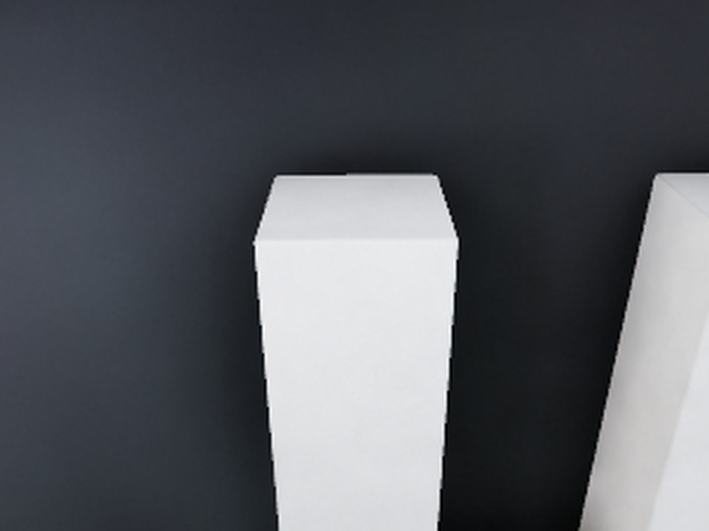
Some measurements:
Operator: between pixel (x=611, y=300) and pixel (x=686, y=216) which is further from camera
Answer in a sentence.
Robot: Pixel (x=611, y=300) is farther.
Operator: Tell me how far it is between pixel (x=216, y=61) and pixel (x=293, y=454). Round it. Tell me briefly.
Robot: About 0.07 meters apart.
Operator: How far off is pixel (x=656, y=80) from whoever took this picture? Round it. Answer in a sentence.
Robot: I'd estimate 0.12 meters.
